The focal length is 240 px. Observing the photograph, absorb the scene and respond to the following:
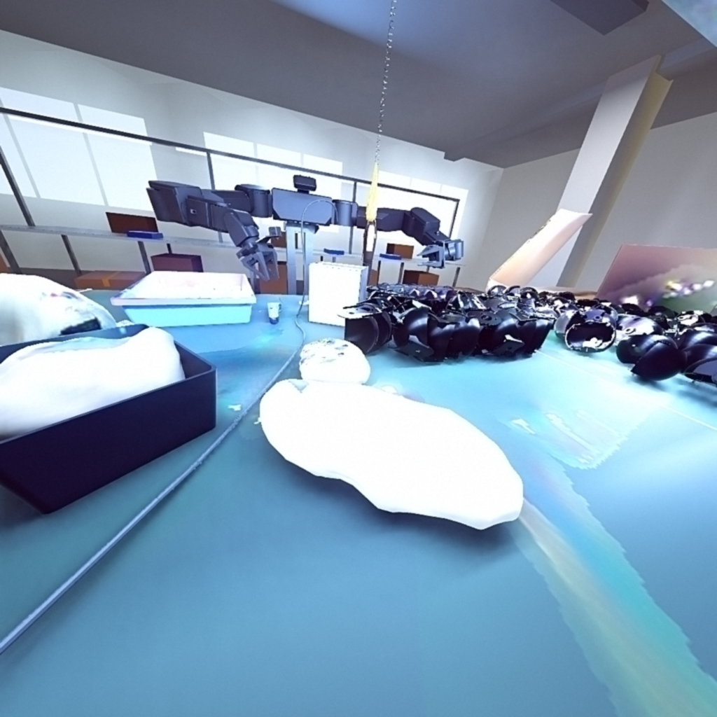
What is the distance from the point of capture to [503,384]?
1.384ft

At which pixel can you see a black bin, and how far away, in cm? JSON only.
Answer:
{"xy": [105, 438], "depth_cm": 18.3}

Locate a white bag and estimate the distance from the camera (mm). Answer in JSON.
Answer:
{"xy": [309, 416], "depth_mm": 228}

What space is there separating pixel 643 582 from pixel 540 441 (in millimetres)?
139

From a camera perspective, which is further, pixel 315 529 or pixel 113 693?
pixel 315 529

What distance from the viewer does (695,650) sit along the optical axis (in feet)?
0.471

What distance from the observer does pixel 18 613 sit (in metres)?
0.131

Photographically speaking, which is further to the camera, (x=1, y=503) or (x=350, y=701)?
(x=1, y=503)

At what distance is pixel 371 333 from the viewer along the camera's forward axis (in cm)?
49.1

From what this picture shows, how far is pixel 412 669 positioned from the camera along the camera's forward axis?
12.7cm

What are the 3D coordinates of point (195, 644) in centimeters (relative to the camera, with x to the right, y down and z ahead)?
(-8.7, 15.2, 12.7)

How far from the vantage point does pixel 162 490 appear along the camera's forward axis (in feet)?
0.650

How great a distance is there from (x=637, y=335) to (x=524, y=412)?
464 millimetres

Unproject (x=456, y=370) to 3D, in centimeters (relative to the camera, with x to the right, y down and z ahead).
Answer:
(18.7, 2.2, 45.5)

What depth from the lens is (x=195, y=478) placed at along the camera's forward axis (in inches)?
8.28

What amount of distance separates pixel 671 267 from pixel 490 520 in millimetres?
1442

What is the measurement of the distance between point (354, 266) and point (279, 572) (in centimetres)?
61.8

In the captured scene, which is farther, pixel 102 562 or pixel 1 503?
pixel 1 503

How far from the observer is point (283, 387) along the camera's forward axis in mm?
258
